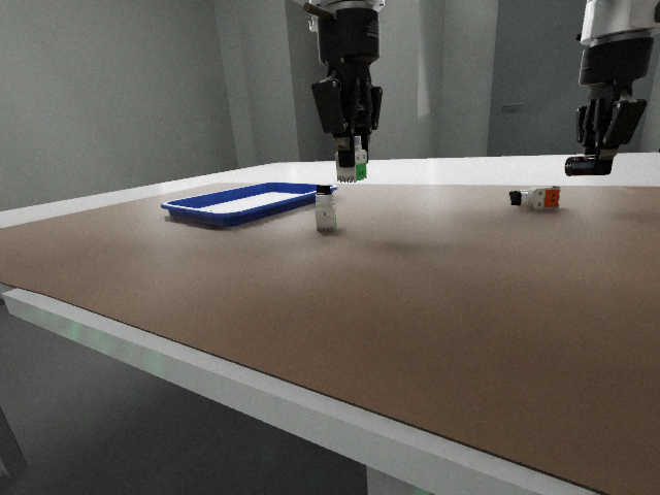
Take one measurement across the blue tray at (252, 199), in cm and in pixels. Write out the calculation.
True span ~ 34.0 cm
Edges: (181, 217), (338, 187)
Span in the image = sqrt((338 - 181)**2 + (217 - 187)**2) = 160 px
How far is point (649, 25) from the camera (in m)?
0.409
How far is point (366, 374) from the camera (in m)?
0.216
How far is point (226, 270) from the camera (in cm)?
40.6
